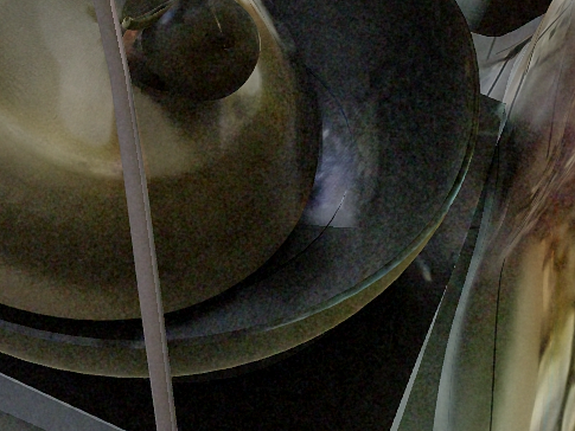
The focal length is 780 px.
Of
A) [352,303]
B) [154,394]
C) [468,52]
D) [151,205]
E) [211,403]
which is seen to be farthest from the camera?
[211,403]

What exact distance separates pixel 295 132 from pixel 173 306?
11.9cm

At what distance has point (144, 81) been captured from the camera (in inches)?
13.40

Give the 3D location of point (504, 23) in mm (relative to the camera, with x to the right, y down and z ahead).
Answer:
(304, -270, 1087)

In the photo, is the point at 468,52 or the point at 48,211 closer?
the point at 48,211

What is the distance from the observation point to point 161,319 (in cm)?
22.4

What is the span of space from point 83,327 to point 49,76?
0.364ft

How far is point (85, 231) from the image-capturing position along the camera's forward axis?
323 millimetres

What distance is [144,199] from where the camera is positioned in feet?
0.76

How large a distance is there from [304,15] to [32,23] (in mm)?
188

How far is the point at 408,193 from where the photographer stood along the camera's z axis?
380 millimetres

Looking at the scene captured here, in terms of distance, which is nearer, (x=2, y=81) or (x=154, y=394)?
(x=154, y=394)

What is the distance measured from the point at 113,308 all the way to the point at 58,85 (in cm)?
9.8

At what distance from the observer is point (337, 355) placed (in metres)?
0.41

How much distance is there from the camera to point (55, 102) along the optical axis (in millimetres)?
318

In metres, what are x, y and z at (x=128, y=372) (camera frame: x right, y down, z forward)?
(-0.058, 0.057, 0.285)

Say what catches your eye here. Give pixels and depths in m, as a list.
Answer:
- long thin rod [165,410]: 0.217 m

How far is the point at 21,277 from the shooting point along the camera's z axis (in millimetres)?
319
